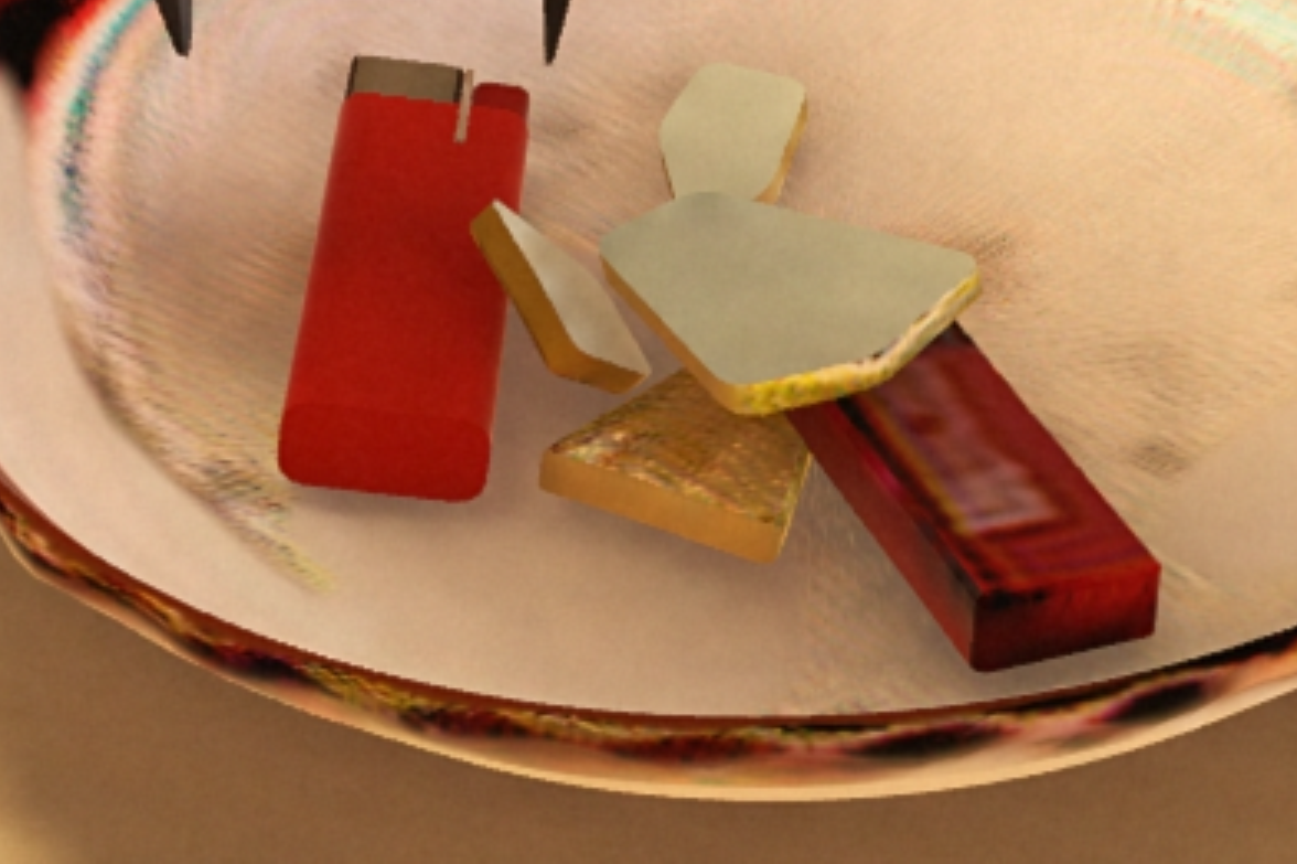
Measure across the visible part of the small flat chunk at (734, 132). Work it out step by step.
Real span ≈ 1.9 cm
Edges: (661, 127), (800, 137)
Span in pixels = √((800 - 661)² + (137 - 127)²) = 139 px
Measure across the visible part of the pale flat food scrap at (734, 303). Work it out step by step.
Real span ≈ 4.1 cm
Edges: (606, 273), (922, 349)
Span in pixels = √((922 - 606)² + (349 - 273)²) = 325 px
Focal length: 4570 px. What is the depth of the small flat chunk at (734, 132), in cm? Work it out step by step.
Depth = focal length · real span / span in pixels = 4570 · 1.9 / 139 = 62.5 cm
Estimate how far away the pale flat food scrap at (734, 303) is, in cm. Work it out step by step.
Depth = focal length · real span / span in pixels = 4570 · 4.1 / 325 = 57.7 cm
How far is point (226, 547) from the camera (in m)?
0.532
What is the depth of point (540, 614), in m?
0.531
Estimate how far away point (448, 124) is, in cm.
59.2
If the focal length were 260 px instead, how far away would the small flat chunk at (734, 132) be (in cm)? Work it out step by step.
Depth = focal length · real span / span in pixels = 260 · 1.9 / 139 = 3.6 cm
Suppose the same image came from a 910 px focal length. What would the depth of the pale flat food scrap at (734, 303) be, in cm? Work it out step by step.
Depth = focal length · real span / span in pixels = 910 · 4.1 / 325 = 11.5 cm
